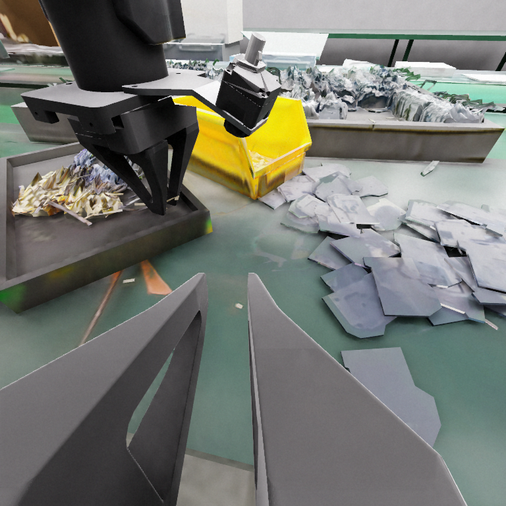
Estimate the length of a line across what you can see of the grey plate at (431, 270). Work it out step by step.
True size ≈ 5.6 cm
Edges: (406, 235), (453, 285)
Size in the image = sqrt((453 - 406)^2 + (285 - 235)^2) = 69 px
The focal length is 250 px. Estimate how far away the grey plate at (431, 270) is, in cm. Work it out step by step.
Distance = focal length * true size / size in the image = 250 * 5.6 / 69 = 20.3 cm
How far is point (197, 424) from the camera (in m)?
0.124
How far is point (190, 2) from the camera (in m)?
1.194
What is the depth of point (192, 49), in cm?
127.0
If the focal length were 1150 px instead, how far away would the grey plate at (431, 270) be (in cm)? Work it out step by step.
Distance = focal length * true size / size in the image = 1150 * 5.6 / 69 = 93.3 cm
